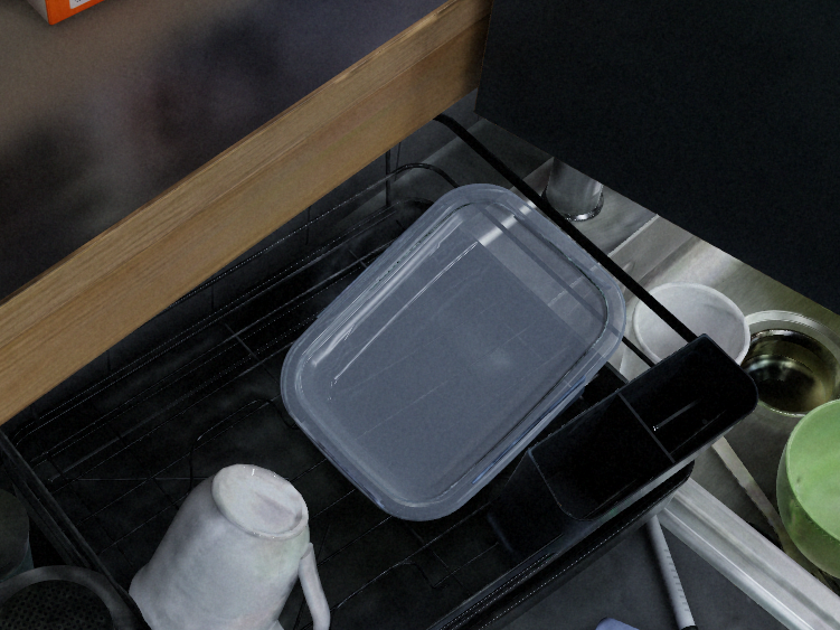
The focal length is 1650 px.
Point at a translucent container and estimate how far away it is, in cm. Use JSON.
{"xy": [505, 287], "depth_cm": 105.5}
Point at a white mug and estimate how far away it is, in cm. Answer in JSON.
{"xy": [229, 561], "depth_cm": 91.7}
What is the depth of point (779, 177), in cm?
55.7
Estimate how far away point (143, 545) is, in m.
1.076
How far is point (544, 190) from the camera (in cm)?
129.0
